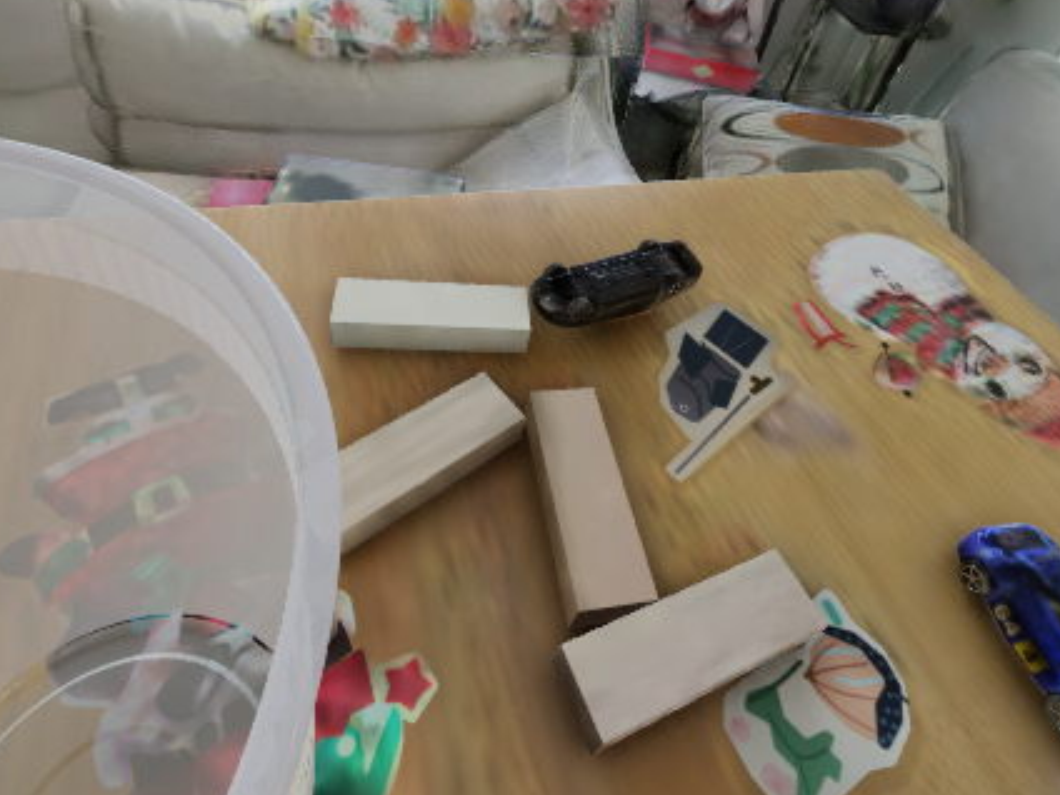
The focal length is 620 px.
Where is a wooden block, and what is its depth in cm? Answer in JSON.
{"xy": [486, 426], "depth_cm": 20.9}
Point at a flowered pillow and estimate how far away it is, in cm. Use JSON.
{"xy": [506, 16], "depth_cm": 117.6}
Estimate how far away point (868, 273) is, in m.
0.326
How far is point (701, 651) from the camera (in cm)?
17.0
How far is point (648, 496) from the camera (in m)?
0.217
